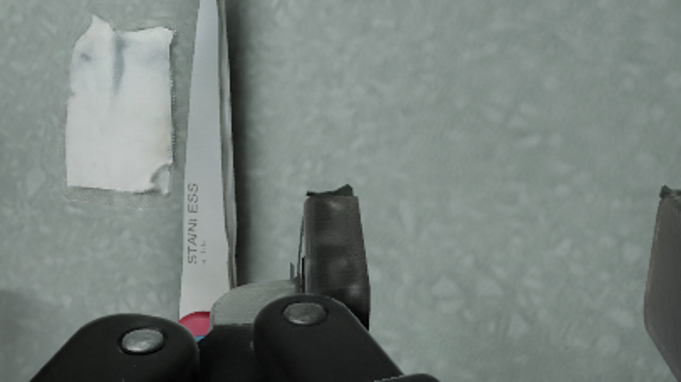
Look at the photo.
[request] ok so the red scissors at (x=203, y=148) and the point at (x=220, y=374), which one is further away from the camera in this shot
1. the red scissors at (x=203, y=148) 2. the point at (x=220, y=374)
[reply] 1
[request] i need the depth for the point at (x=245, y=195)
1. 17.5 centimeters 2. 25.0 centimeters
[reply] 2
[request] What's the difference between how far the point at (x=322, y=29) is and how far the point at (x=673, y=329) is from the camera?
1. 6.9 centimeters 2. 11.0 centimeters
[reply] 1
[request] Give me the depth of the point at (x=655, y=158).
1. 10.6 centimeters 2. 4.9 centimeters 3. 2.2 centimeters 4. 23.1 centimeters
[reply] 4
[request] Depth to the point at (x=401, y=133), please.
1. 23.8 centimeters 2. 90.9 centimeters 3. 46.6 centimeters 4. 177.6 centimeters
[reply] 1
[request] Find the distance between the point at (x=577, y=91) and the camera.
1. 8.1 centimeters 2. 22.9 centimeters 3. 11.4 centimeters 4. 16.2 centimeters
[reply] 2
